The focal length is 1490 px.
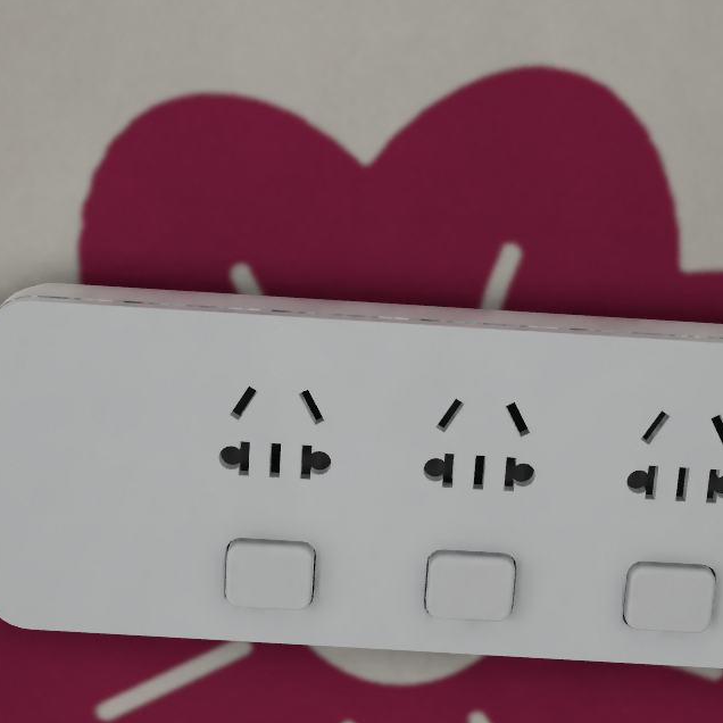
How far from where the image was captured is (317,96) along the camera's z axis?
0.314 metres

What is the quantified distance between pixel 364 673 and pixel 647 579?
76 mm

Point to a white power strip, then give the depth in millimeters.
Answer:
(457, 543), 310 millimeters

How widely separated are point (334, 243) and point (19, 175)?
6.9 cm

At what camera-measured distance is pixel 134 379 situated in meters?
0.302

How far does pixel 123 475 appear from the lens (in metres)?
0.308

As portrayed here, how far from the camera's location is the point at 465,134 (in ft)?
1.038

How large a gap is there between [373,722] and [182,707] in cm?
4.5

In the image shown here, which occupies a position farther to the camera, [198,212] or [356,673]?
[356,673]

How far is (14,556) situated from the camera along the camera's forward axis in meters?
0.312

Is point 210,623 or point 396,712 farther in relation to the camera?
point 396,712

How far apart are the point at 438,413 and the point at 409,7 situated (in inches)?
3.33

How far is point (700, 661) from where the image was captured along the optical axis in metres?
0.316

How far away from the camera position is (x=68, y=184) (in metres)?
0.320

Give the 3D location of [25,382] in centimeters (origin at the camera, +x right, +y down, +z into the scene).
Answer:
(-6.8, 0.4, 30.3)

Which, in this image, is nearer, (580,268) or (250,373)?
(250,373)

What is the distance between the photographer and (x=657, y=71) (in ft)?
1.025

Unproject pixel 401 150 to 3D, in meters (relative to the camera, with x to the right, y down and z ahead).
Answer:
(0.009, -0.045, 0.317)
